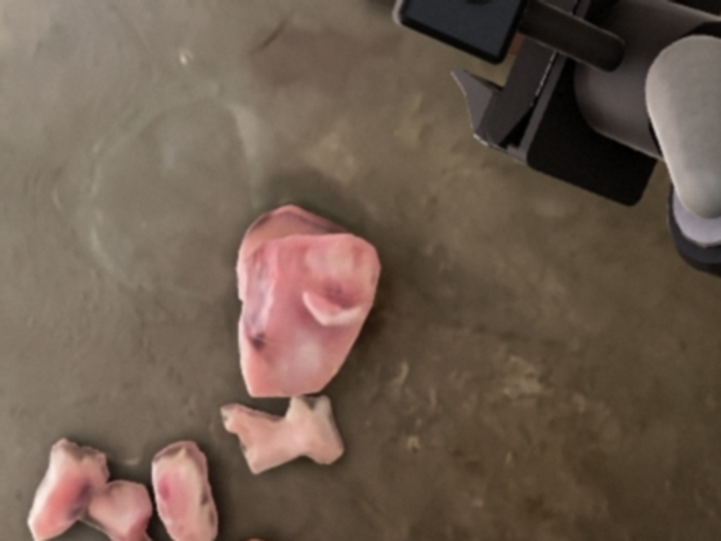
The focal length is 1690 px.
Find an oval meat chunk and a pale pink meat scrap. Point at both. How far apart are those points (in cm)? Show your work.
Oval meat chunk: pixel (175, 482), depth ≈ 89.4 cm
Pale pink meat scrap: pixel (317, 437), depth ≈ 88.9 cm
Offset in the image plane ≈ 8.0 cm
Depth offset = 89.4 − 88.9 = 0.5 cm
Total distance = √(offset in the image plane² + depth offset²) = √(8.0² + 0.5²) = 8.0 cm
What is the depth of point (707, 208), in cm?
56.8
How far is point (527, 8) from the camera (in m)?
0.603
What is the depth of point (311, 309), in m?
0.835
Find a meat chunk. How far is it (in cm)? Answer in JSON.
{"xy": [108, 514], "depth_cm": 91.5}
